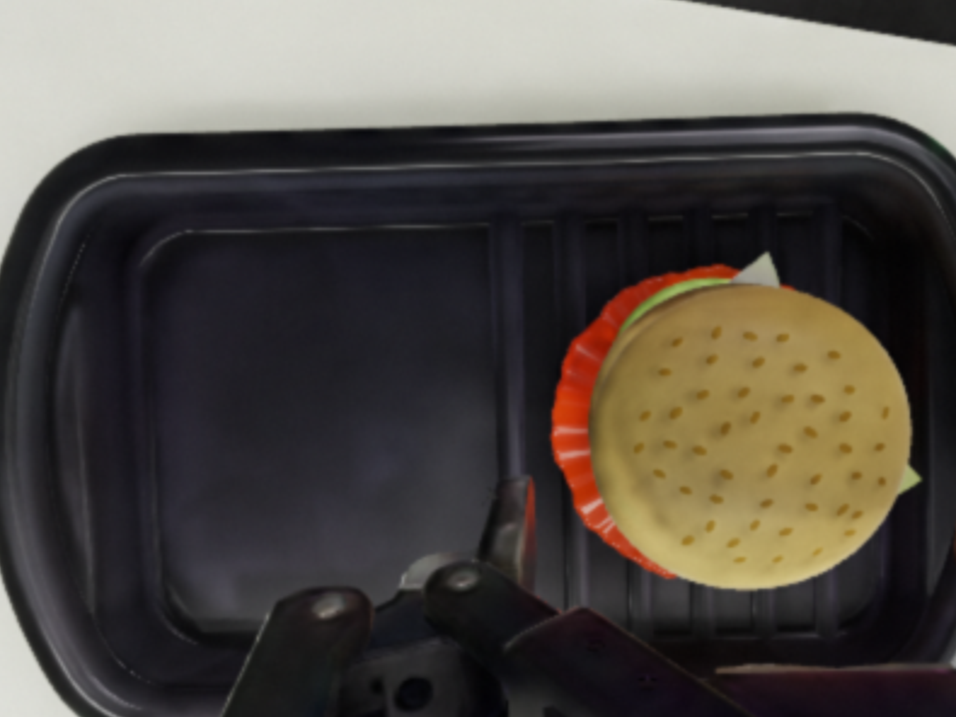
teleop check: sideways distance from claw to the spot at (27, 134)? In inches, please. 7.4 in left
left or right for the spot at (272, 236) left
How far past the fingertips, in the pointing direction, is the spot at (27, 134)? In inches, please. 2.7 in
Vertical offset of the spot at (272, 236) w.r.t. gripper axis, tool frame. In inches, please. 1.9 in up
Along the tool's pointing axis, how far past the tip is the spot at (272, 236)? In inches, please. 2.4 in
